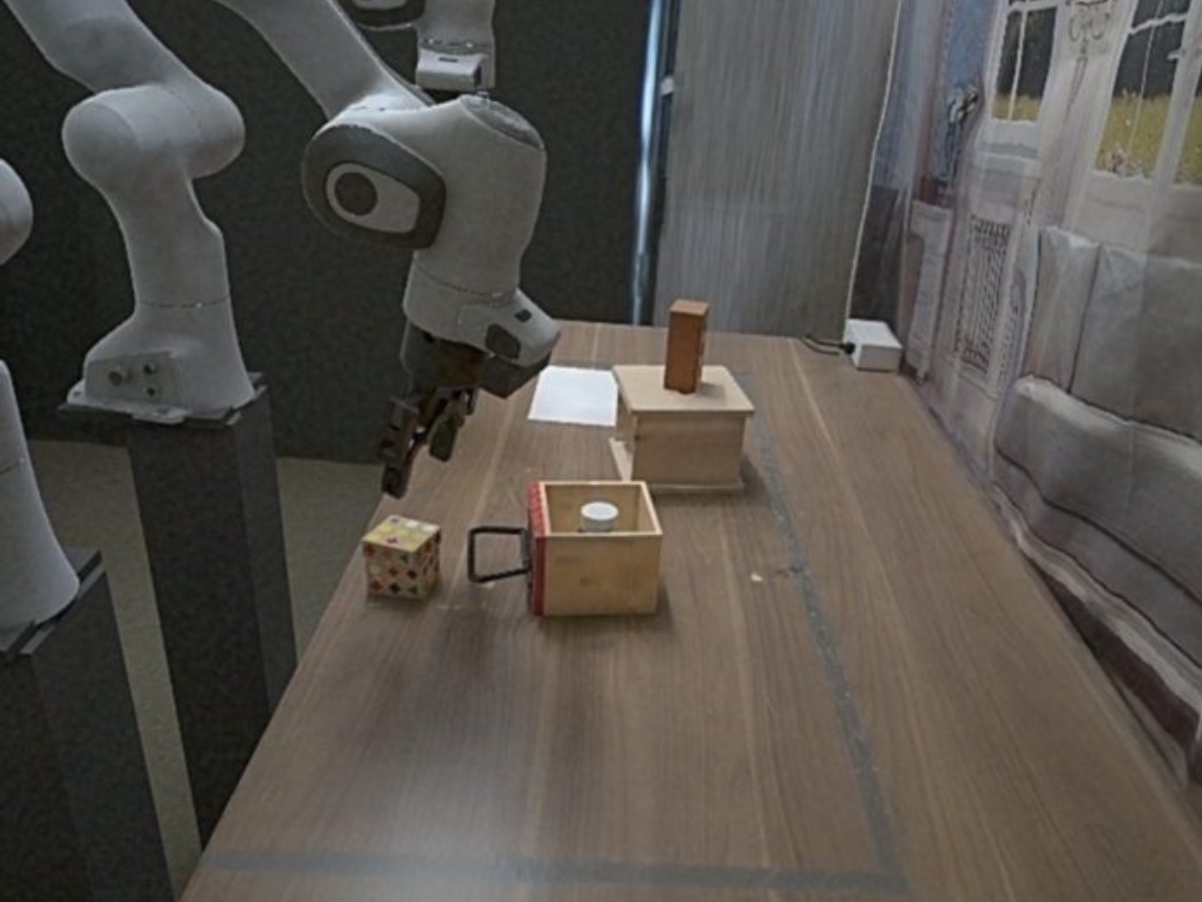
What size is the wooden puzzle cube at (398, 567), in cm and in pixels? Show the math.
Physical span ≈ 7.9 cm
Endpoints: (397, 596), (402, 517)
Span in the image = √((402 - 397)² + (596 - 517)²) = 79 px
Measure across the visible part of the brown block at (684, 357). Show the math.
Physical span ≈ 10.7 cm
Endpoints: (681, 391), (690, 302)
Span in the image = √((690 - 681)² + (391 - 302)²) = 89 px
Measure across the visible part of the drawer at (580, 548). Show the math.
Physical span ≈ 19.4 cm
Endpoints: (467, 548), (660, 548)
Span in the image = 660 - 467 = 193 px
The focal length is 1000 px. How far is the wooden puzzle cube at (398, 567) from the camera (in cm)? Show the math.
Distance = focal length · physical span / span in the image = 1000 · 7.9 / 79 = 100.0 cm
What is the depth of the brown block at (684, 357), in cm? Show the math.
Distance = focal length · physical span / span in the image = 1000 · 10.7 / 89 = 120.2 cm
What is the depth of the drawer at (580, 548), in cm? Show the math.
Distance = focal length · physical span / span in the image = 1000 · 19.4 / 193 = 100.5 cm
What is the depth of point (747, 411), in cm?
118.9
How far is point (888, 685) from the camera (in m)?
0.918
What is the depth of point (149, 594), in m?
2.445
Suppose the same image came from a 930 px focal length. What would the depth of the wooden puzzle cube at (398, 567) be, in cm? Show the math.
Distance = focal length · physical span / span in the image = 930 · 7.9 / 79 = 93.0 cm
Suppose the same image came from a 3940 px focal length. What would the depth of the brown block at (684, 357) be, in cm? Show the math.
Distance = focal length · physical span / span in the image = 3940 · 10.7 / 89 = 473.7 cm
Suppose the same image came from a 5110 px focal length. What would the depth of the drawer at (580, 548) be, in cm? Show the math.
Distance = focal length · physical span / span in the image = 5110 · 19.4 / 193 = 513.6 cm
